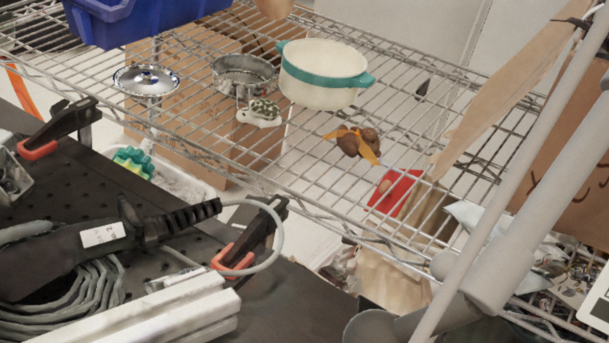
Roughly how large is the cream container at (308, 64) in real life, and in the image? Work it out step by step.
Actual size ≈ 13.1 cm
Edges: (279, 74), (370, 74)
Apparent size = 370 − 279 = 91 px
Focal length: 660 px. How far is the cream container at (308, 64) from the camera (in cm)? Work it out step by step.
Distance from the camera = focal length × actual size / apparent size = 660 × 13.1 / 91 = 95.0 cm
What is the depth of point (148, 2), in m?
1.035
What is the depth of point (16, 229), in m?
0.564
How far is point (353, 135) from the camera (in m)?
0.879
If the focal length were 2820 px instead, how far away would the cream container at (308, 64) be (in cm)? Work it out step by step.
Distance from the camera = focal length × actual size / apparent size = 2820 × 13.1 / 91 = 406.0 cm
